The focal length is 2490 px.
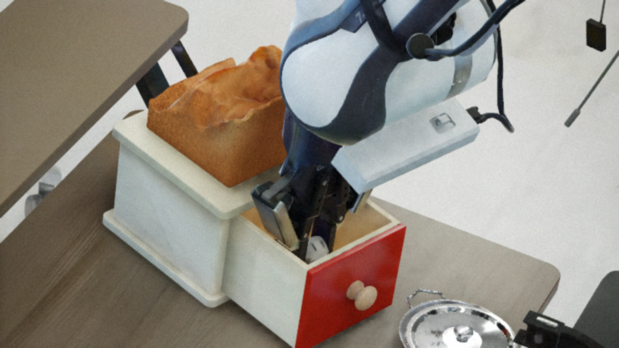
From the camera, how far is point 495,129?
3.72 metres

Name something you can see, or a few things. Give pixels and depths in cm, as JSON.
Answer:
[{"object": "wooden box", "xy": [176, 194], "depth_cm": 216.0}]

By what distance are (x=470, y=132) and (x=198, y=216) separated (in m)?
0.26

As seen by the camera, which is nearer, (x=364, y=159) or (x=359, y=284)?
(x=364, y=159)

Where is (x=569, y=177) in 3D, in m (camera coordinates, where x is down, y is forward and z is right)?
(0.005, 3.644, 0.380)

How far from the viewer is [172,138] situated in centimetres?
216.6

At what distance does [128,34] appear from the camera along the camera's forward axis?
2.27m

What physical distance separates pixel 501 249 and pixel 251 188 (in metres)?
0.28

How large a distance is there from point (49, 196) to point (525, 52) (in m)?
1.74

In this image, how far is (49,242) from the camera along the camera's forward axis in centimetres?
222.3

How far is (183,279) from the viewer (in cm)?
219.0

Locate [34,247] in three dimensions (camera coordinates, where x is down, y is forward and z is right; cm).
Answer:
(6.5, 221.5, -24.4)

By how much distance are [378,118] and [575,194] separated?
1767 mm

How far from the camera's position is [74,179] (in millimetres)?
2302

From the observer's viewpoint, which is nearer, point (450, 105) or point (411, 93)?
point (411, 93)

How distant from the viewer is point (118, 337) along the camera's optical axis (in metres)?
2.13

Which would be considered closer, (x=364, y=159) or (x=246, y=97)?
(x=364, y=159)

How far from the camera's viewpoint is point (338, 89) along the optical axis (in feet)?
6.10
